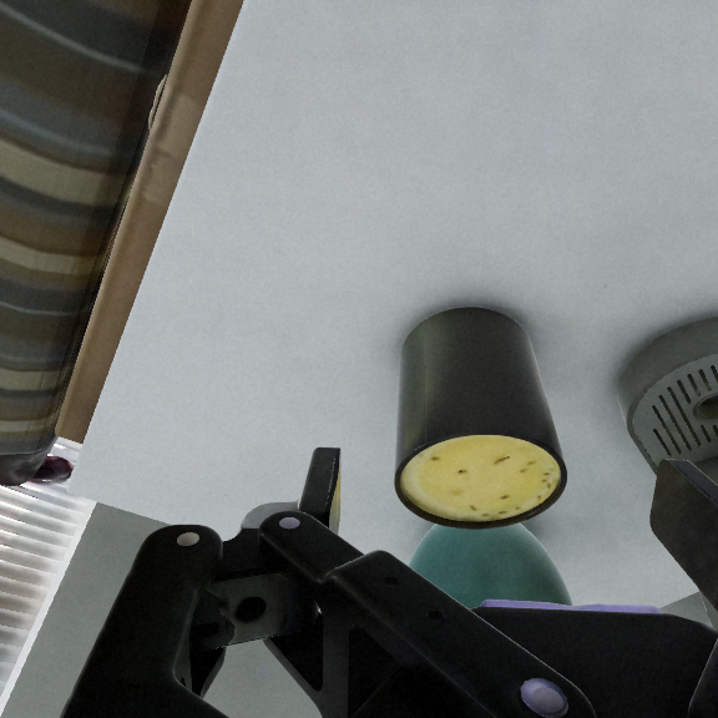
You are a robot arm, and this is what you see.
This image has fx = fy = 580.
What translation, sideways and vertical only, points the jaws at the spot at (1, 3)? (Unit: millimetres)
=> Jog 222mm left and 169mm up.
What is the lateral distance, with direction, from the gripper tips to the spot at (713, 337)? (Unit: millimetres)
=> That's 159mm right.
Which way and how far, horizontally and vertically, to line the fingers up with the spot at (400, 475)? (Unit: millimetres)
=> 21mm left and 63mm down in the end effector's frame.
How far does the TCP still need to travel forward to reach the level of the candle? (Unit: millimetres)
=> Approx. 117mm.
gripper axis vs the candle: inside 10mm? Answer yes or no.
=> No
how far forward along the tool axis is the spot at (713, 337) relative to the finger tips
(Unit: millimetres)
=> That'd be 168mm.
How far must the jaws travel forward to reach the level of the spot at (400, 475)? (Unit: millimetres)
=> Around 114mm to go.
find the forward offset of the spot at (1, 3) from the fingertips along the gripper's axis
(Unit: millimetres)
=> I'd say 166mm.
